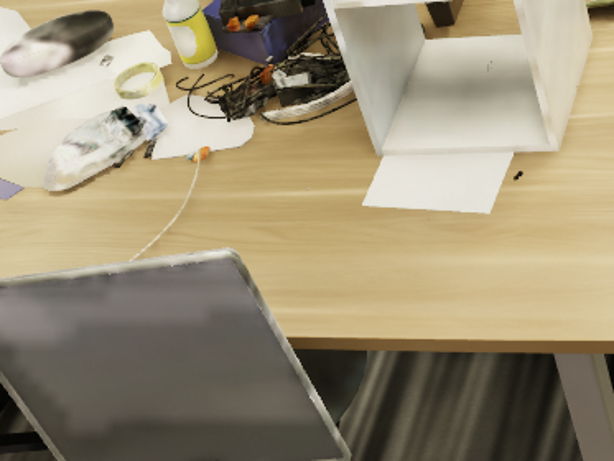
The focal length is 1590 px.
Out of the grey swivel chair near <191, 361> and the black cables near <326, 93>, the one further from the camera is the black cables.
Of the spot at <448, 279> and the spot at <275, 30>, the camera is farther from the spot at <275, 30>.
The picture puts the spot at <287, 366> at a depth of 2.34 meters.
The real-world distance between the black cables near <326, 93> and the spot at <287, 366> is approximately 0.67 meters.
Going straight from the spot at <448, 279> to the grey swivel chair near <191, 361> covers 0.41 meters.
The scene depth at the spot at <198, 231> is 2.67 meters.
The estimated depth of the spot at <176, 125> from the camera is 2.91 meters.
